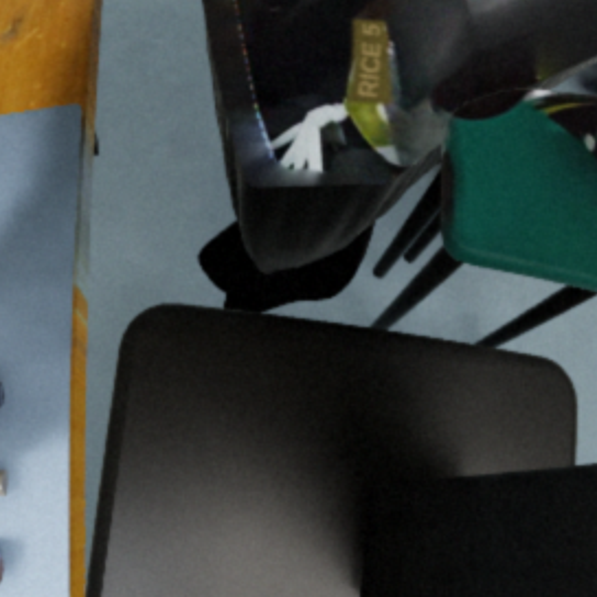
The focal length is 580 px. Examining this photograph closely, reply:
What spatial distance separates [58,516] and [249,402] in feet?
1.899

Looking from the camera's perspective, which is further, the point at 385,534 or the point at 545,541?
the point at 385,534

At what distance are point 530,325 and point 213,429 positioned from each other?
20.95 inches

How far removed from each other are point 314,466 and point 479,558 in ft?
1.098

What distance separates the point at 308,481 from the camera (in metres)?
0.711

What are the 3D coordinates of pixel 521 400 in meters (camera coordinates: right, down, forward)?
(0.327, 0.131, 0.799)

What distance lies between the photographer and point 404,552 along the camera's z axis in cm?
56.5

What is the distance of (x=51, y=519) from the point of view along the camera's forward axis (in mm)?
155

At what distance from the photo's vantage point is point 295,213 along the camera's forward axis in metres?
0.664

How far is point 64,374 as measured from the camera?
171 millimetres

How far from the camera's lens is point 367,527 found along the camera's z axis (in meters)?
0.705

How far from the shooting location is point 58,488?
15.9 centimetres

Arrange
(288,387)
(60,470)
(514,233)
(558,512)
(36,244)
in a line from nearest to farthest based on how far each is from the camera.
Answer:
(60,470), (36,244), (558,512), (514,233), (288,387)

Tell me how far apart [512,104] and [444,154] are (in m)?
0.136

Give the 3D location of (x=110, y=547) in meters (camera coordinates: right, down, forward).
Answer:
(-0.225, 0.306, 0.642)

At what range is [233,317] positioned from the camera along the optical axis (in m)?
0.767

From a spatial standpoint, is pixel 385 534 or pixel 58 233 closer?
pixel 58 233
